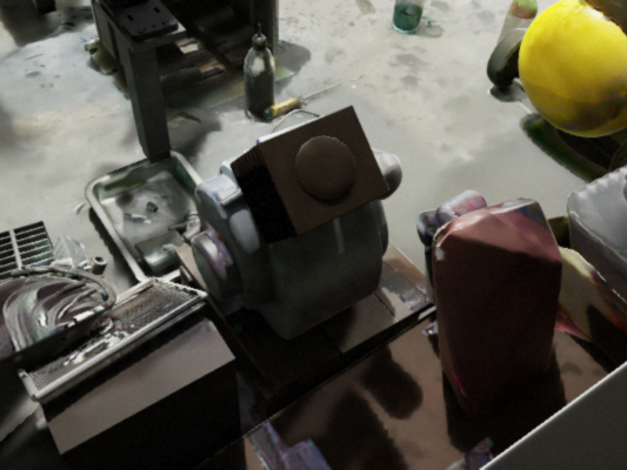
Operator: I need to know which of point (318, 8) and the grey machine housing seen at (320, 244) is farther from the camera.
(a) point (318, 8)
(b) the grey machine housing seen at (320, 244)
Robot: (a) point (318, 8)
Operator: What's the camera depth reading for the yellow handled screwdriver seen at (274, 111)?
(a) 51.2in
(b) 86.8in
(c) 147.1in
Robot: (a) 51.2in
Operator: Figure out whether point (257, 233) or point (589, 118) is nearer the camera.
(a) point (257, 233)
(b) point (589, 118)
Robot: (a) point (257, 233)
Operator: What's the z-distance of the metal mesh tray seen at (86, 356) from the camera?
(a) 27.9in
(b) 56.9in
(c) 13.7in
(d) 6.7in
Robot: (a) 27.9in
